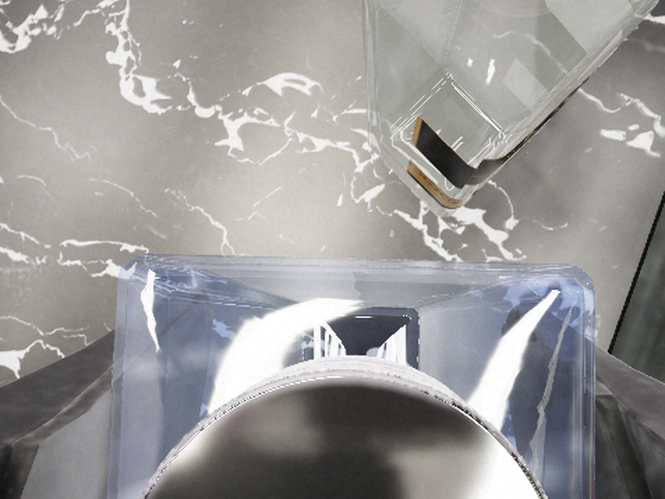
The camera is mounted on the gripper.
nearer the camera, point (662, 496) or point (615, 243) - point (662, 496)
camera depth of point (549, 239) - 39 centimeters
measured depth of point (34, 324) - 40 centimeters
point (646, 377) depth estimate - 10 centimeters
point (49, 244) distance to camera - 40 centimeters
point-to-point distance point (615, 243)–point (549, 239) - 3 centimeters
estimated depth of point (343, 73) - 40 centimeters
